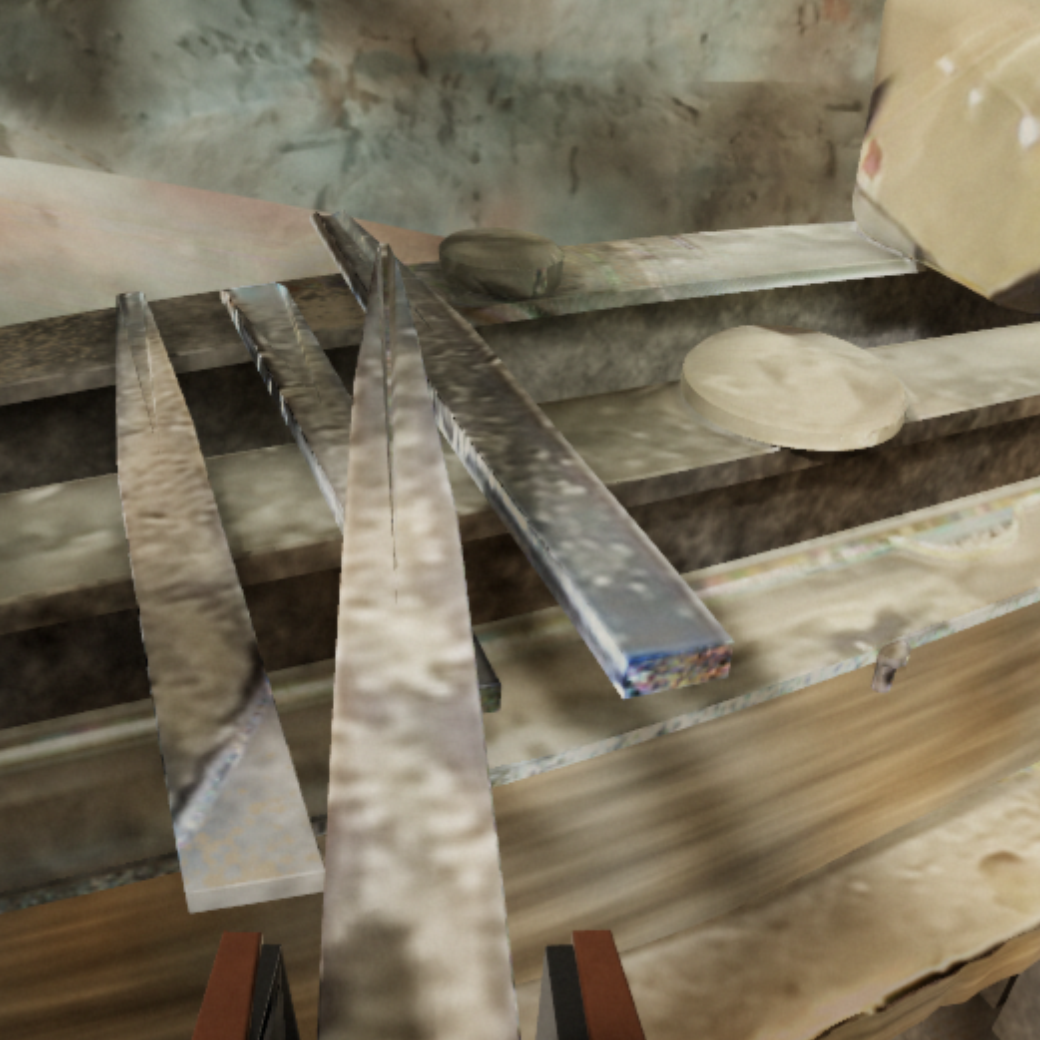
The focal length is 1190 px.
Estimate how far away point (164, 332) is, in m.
0.46
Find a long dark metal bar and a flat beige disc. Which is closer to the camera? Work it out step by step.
Long dark metal bar: at (613, 593), depth ≈ 27.6 cm
Flat beige disc: at (735, 374), depth ≈ 39.1 cm
Comparison: 27.6 < 39.1
Closer: long dark metal bar
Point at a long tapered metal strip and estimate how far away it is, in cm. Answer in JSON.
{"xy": [420, 969], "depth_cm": 14.6}
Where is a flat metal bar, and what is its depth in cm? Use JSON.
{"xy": [202, 619], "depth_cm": 27.6}
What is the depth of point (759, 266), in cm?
53.1
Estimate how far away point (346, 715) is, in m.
0.18
